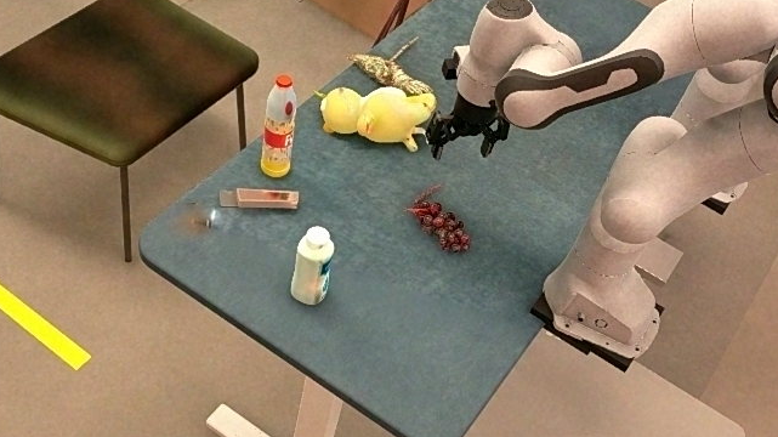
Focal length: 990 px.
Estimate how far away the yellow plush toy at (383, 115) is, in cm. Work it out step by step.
Physical span: about 21.3 cm
Endpoints: (319, 105), (420, 122)
Span in pixels = sqrt((420 - 319)^2 + (122 - 105)^2) = 102 px
Distance = focal length * physical span / span in pixels = 990 * 21.3 / 102 = 206.7 cm
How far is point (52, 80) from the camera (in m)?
2.58
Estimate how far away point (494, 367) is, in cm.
176.5
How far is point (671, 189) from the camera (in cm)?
151.1
